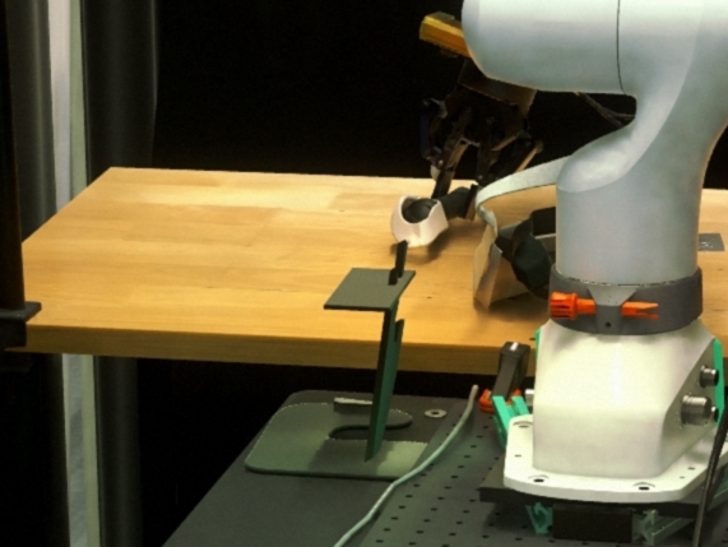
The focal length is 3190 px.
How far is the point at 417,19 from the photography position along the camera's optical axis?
366.8 cm

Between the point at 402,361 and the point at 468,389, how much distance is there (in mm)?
912

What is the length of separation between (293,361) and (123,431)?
4.954 feet

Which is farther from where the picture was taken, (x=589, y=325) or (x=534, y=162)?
(x=534, y=162)

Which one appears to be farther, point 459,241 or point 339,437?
point 459,241

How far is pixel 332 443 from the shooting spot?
8.648 ft

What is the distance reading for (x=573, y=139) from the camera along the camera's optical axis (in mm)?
3646

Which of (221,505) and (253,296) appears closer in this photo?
(221,505)

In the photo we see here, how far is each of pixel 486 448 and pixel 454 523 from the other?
17.7cm

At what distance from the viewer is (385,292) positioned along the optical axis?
2576mm

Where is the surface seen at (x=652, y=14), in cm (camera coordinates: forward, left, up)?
(237.4, -21.4, 19.2)

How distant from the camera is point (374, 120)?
372.0 centimetres

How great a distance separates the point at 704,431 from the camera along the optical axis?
2.479 meters

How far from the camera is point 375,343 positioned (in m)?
2.878

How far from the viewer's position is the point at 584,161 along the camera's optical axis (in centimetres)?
243.6

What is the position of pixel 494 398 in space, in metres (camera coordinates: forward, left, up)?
(2.629, -0.107, -0.103)

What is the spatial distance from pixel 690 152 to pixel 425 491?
0.340 metres
